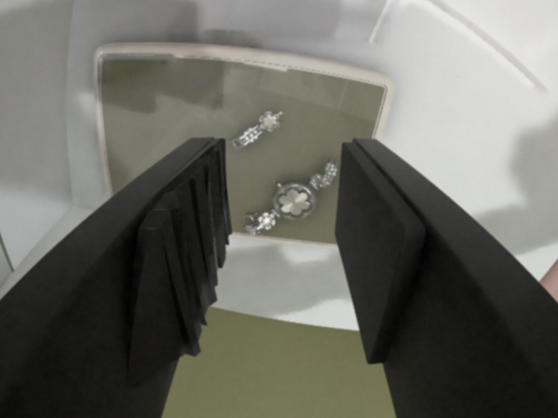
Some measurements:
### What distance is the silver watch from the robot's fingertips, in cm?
11.3

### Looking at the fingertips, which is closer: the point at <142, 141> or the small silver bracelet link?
small silver bracelet link

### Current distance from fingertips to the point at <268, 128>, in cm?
10.2

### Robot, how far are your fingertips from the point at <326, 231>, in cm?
14.4

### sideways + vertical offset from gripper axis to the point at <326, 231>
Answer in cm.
right by 3.0, down by 7.9

